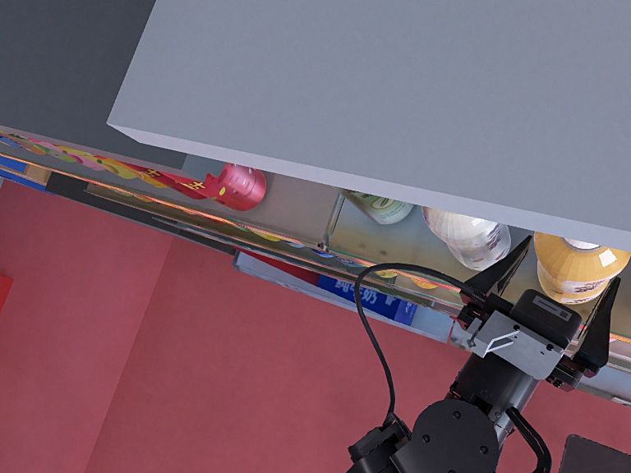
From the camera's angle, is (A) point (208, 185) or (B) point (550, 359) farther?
(A) point (208, 185)

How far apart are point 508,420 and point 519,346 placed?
0.079 meters

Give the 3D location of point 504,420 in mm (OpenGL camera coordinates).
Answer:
(151, -147, -394)

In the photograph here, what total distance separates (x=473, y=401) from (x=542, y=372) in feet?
0.232

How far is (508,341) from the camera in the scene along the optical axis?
0.356 m

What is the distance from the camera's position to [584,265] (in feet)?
1.157

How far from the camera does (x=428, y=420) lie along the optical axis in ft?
1.114

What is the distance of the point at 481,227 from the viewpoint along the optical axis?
398mm

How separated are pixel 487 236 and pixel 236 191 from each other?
33.9 centimetres

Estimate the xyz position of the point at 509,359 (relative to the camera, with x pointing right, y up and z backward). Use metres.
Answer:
(0.148, -0.094, -0.377)

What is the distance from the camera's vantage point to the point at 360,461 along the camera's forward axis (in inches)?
16.21

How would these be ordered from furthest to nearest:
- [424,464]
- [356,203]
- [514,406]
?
1. [356,203]
2. [514,406]
3. [424,464]

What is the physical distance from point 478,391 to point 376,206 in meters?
0.219

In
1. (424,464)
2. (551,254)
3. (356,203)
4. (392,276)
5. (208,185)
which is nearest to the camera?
(424,464)

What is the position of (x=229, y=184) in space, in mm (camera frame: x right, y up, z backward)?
(-108, 66, -621)

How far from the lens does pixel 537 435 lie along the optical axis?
0.368m

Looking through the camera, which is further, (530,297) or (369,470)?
(369,470)

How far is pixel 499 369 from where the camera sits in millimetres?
399

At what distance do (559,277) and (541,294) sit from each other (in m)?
0.039

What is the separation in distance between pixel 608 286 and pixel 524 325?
11.7 centimetres

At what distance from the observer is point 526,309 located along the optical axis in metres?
0.341

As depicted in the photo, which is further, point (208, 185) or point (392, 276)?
point (392, 276)

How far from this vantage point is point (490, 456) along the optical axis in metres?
0.321
